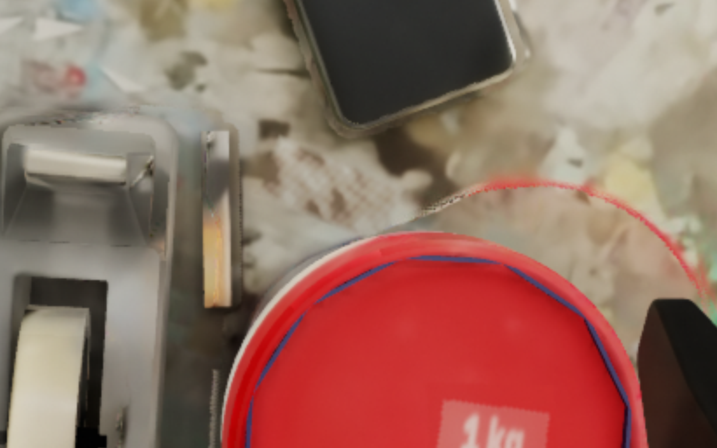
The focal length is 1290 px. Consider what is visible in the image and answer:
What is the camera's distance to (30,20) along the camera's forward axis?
48.4 cm

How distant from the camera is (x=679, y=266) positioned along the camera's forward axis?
531 millimetres

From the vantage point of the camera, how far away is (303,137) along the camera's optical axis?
50.3 cm

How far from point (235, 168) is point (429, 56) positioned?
0.087 meters

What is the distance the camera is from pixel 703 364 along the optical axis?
0.427 ft

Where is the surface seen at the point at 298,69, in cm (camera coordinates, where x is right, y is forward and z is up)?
(-2.3, 50.1, 6.0)

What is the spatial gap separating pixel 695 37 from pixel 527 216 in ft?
0.325

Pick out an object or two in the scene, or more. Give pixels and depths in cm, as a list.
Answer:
- small strip (217, 258): 49.4 cm

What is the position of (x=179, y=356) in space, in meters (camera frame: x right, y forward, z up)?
(-0.070, 0.501, -0.051)

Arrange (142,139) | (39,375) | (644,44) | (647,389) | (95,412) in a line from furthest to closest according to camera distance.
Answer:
(644,44)
(95,412)
(142,139)
(39,375)
(647,389)

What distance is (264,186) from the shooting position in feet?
1.647

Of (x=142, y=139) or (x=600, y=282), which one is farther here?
(x=600, y=282)

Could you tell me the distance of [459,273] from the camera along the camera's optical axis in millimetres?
398

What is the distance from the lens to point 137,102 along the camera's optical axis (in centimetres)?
49.2

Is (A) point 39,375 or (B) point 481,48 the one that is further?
(B) point 481,48

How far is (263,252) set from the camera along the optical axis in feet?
1.652

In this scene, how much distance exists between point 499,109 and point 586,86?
37 mm

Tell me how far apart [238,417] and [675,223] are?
225 mm
